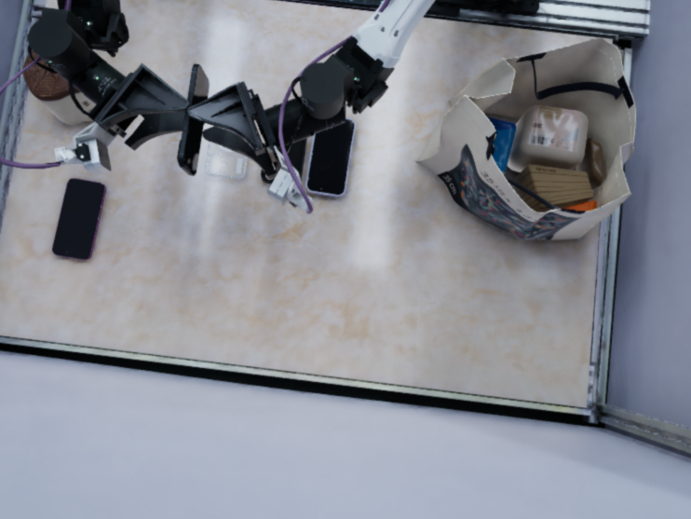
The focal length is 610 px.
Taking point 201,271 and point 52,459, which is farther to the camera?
point 201,271

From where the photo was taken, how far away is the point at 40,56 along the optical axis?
0.79 m

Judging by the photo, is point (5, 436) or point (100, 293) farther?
point (100, 293)

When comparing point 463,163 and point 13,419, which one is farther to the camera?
point 463,163

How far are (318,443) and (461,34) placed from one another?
884mm

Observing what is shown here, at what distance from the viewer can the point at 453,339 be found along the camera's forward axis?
1.10m

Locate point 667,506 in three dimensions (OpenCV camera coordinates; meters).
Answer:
(0.271, 0.208, 0.512)

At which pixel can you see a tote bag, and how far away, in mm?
(569,68), 1022 mm

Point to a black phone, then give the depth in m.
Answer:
(86, 207), 1.126 m

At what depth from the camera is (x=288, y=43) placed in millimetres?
1177

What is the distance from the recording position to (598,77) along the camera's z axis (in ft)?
3.35

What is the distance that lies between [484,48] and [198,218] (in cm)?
63.5

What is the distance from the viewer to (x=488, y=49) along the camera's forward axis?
1.17 meters

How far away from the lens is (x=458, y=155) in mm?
1031

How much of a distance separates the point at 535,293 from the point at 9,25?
45.50 inches

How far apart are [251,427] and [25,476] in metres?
0.31

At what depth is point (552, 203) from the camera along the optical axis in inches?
39.49

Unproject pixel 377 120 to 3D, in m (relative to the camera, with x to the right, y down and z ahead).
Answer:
(0.061, -0.263, 1.156)

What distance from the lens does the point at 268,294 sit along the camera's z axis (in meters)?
1.11
